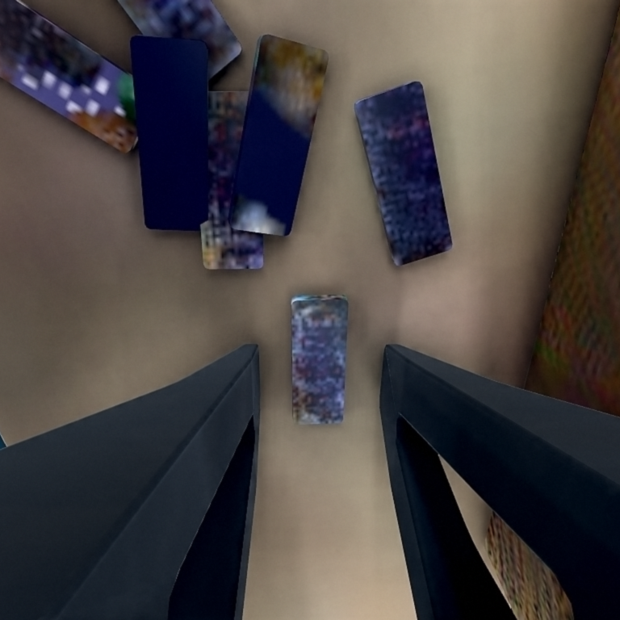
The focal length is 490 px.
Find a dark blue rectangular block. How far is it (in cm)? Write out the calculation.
Pixel: (161, 78)
Edges: (169, 37), (169, 230)
Size in the image = 230 - 37 = 193 px
Physical size ~ 2.8 cm
Distance = focal length * physical size / size in the image = 490 * 2.8 / 193 = 7.1 cm
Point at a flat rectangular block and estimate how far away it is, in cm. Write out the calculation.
Pixel: (315, 362)
Edges: (291, 359), (346, 359)
Size in the image = 346 - 291 = 55 px
Physical size ~ 1.0 cm
Distance = focal length * physical size / size in the image = 490 * 1.0 / 55 = 8.9 cm
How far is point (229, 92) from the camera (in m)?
0.071
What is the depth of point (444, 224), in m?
0.082
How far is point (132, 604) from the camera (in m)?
0.028
